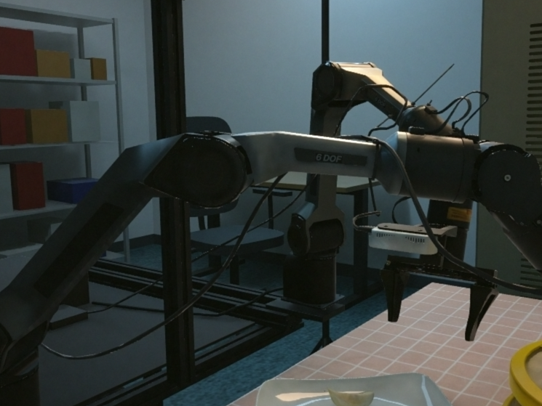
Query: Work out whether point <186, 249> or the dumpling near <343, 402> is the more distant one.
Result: point <186, 249>
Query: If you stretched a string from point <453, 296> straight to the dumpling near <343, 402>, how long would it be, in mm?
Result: 558 mm
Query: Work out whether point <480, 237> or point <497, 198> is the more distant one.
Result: point <480, 237>
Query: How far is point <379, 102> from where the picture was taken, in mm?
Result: 877 mm
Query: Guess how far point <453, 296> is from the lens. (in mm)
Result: 1192 mm
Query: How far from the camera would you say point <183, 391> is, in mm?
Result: 2449 mm
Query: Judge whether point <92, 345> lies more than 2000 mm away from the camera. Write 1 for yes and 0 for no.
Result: 0
